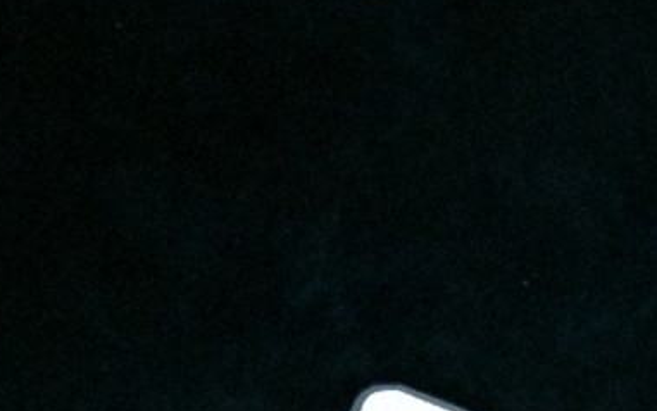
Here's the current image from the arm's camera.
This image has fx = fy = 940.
Seen from the camera, point (354, 330) lies at a depth of 11.7 in.
From the viewpoint of this photo, point (633, 187) is 11.6 in away.
Looking through the camera, point (385, 152) is about 11.2 in away.
Measured in 3D, the distance from point (535, 358) to point (492, 297) is 1.0 in.
The Euclidean distance from point (385, 152) to point (633, 187) measures 3.0 in.
Judging by eye, point (535, 358) is 12.0 in from the camera.
